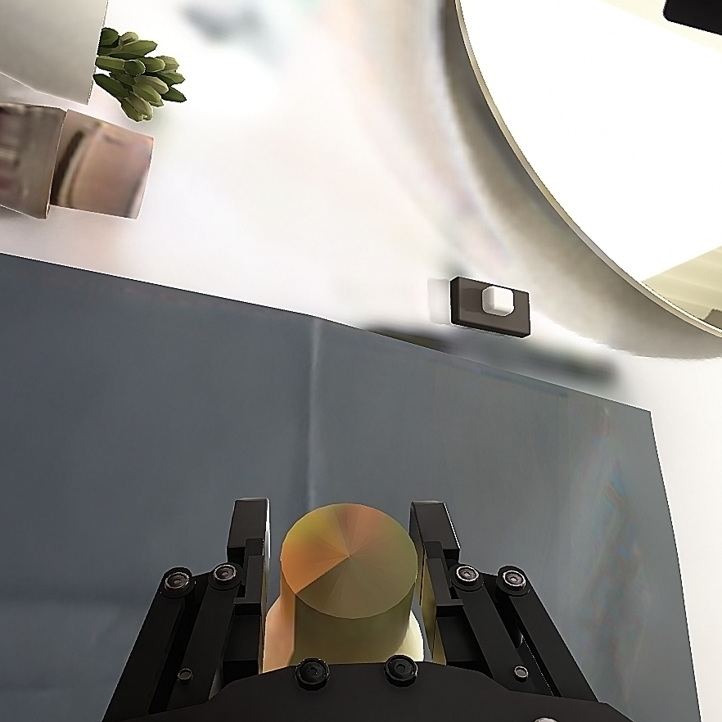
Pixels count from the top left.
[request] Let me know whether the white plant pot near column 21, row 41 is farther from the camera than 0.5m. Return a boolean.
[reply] False
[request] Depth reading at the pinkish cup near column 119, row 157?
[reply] 0.388m.
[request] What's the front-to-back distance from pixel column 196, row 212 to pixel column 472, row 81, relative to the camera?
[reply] 0.160m.
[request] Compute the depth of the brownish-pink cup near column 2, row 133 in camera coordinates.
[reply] 0.357m.
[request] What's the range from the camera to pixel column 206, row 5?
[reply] 0.529m.
